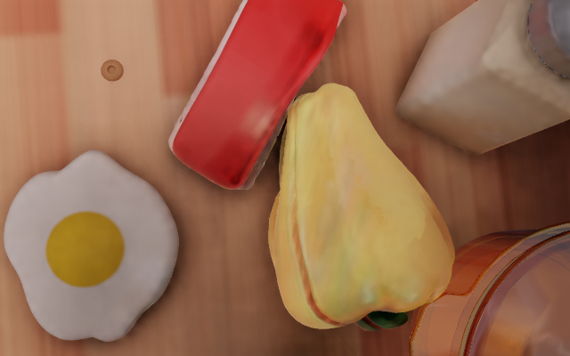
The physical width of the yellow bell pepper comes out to 49mm.
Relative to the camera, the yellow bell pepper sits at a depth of 149mm.
